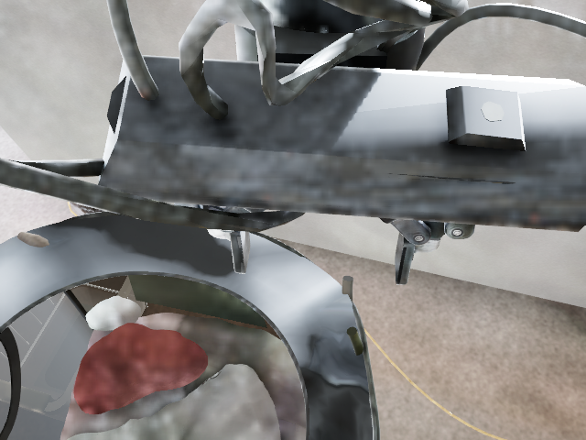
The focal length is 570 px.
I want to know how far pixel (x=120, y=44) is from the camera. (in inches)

approx. 5.7 in

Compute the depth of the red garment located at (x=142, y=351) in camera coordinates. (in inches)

approx. 23.3 in

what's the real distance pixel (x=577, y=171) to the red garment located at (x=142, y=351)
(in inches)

approx. 20.6 in

